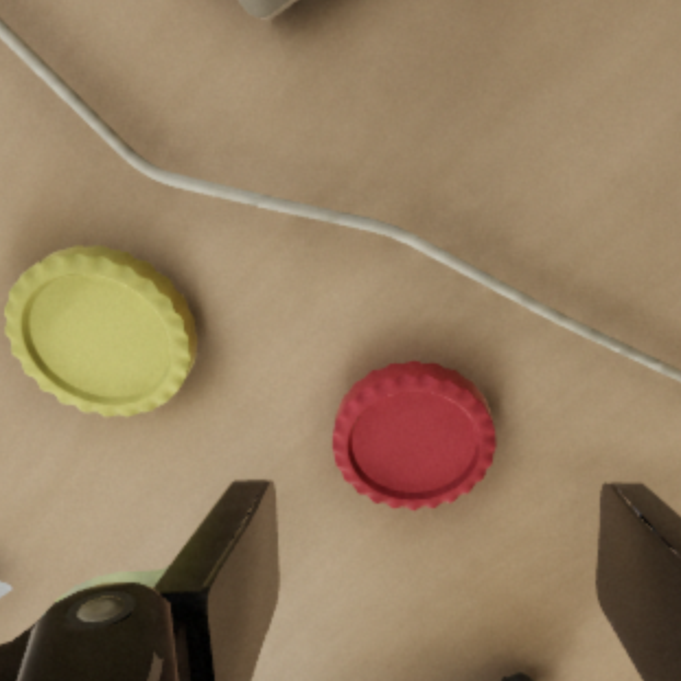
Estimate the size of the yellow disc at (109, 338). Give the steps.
Real span ≈ 3.1 cm
Edges: (35, 264), (169, 398)
Span in pixels = sqrt((169 - 35)^2 + (398 - 264)^2) = 190 px
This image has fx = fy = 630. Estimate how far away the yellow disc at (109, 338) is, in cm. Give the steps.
Depth = focal length * real span / span in pixels = 630 * 3.1 / 190 = 10.3 cm
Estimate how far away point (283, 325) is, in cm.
11.7
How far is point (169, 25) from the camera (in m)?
0.093
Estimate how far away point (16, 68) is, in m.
0.096
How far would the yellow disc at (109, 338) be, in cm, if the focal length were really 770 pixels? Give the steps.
Depth = focal length * real span / span in pixels = 770 * 3.1 / 190 = 12.6 cm
